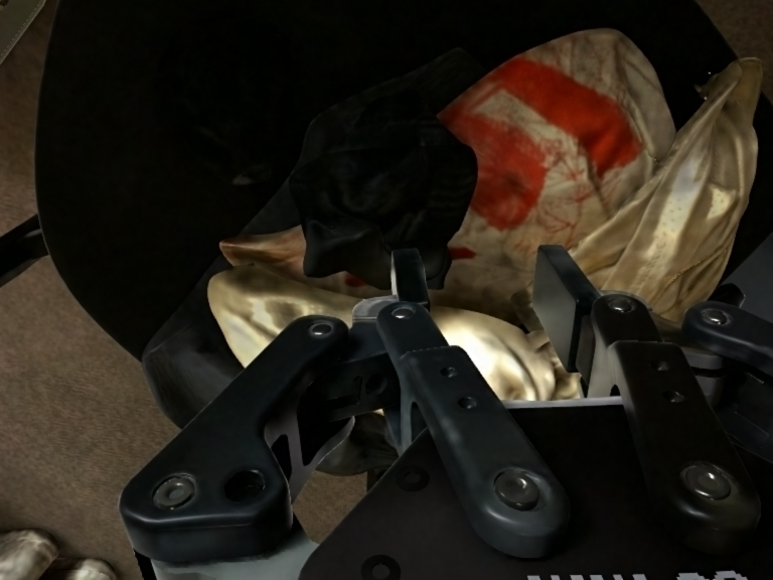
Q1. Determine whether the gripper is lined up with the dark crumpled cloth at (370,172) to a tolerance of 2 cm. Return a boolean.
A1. False

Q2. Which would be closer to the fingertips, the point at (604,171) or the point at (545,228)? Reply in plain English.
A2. Closer one's the point at (545,228).

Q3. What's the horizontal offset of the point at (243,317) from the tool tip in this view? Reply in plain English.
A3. My estimate is 9.3 cm to the left.

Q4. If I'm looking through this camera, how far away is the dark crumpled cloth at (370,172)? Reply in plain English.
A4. Depth: 23.3 cm.

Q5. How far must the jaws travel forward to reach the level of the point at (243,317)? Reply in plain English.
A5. Still 7.7 cm.

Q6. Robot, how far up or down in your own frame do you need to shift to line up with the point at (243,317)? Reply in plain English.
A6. I'd say 5.7 cm down.

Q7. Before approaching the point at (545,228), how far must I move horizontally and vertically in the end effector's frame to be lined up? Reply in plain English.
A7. You'd move 5.4 cm to the right and 2.0 cm down.

